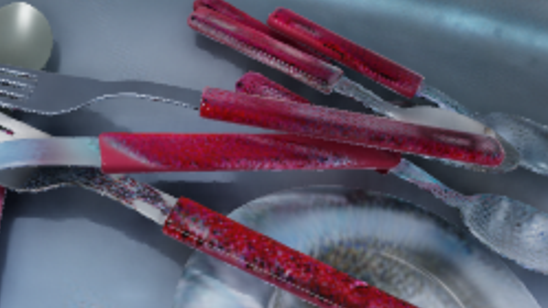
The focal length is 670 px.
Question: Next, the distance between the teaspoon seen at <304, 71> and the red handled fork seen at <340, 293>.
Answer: 92 mm

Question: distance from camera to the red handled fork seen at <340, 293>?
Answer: 181 mm

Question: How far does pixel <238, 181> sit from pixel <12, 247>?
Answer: 75 mm

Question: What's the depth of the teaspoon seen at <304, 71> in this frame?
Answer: 244 mm

